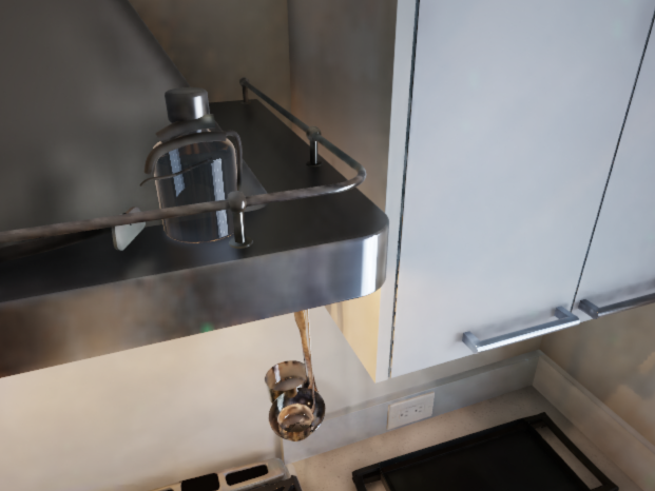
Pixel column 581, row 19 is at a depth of 504 mm.
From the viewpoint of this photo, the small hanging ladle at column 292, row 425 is 694 mm away.
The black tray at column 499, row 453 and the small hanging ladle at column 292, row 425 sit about 644 mm from each other.
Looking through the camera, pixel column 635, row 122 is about 599 mm away.
